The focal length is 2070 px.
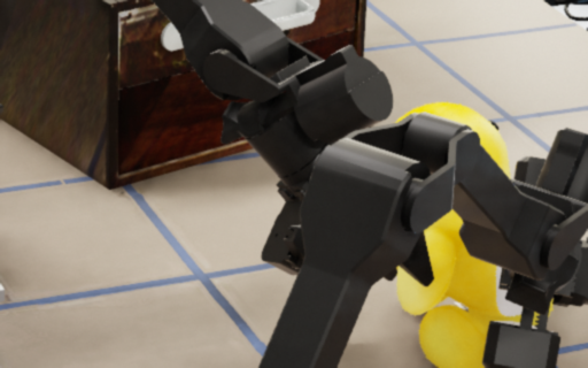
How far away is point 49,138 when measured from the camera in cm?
224.0

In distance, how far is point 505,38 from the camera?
261.8cm

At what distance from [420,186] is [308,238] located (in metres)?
0.084

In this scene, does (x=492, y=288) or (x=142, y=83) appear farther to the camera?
(x=142, y=83)

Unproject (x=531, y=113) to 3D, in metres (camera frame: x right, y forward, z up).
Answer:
(0.276, 2.408, 0.082)

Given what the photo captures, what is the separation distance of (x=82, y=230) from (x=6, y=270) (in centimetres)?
11.2

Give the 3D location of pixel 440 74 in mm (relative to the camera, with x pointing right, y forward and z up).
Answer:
(177, 2502, 133)

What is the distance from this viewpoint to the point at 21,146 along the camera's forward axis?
2.258m

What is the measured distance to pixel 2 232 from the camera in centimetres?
207.2

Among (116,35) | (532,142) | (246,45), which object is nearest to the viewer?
(246,45)

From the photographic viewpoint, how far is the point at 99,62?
2.122 meters

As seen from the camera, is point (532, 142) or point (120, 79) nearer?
point (120, 79)

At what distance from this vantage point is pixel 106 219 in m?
2.110

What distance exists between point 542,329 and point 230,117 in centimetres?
32.2

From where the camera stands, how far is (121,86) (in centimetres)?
213.2

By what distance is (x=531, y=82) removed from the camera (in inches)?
98.13

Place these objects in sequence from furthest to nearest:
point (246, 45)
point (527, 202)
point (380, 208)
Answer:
point (246, 45), point (527, 202), point (380, 208)

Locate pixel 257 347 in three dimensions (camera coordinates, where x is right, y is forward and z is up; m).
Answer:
(-0.033, 1.891, -0.150)

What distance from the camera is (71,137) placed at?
220.3 centimetres

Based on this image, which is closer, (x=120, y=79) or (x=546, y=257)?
(x=546, y=257)

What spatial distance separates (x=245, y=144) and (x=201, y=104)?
0.084 m

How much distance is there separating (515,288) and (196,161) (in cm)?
66.1

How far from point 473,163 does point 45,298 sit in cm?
62.4
